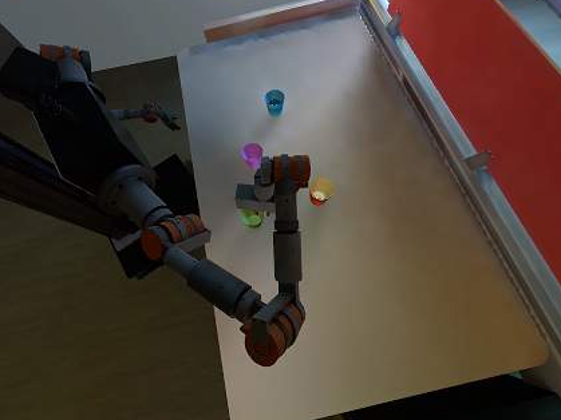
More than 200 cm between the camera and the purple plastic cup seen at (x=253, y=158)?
no

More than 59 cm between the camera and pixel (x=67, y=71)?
yes

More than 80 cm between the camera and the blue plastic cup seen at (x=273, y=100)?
yes

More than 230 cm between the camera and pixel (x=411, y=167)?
no

